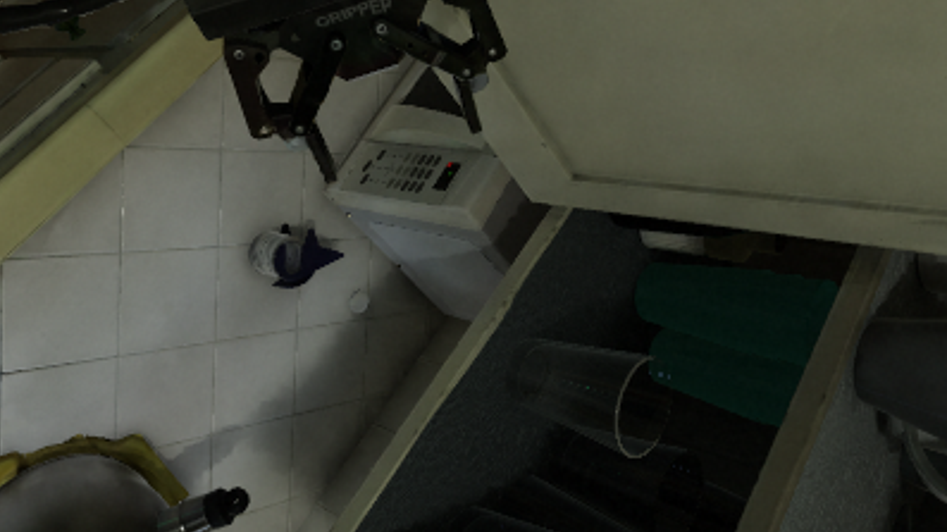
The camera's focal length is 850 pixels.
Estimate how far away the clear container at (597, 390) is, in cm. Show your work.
True size ≈ 15.0 cm
Edges: (516, 346), (667, 419)
Apparent size = √((667 - 516)² + (419 - 346)²) = 168 px
Distance = focal length × true size / apparent size = 850 × 15.0 / 168 = 75.9 cm
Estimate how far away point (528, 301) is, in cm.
80.0
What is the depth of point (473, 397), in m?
0.76
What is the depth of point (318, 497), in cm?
109.7
